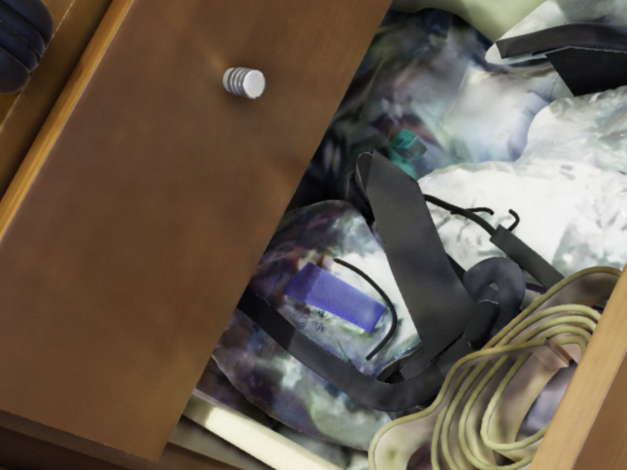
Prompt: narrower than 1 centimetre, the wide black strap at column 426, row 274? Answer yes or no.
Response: No.

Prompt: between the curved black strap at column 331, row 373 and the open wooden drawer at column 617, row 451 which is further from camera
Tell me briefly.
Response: The farther one is the curved black strap.

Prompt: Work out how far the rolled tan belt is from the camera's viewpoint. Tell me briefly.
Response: About 38.3 centimetres from the camera.

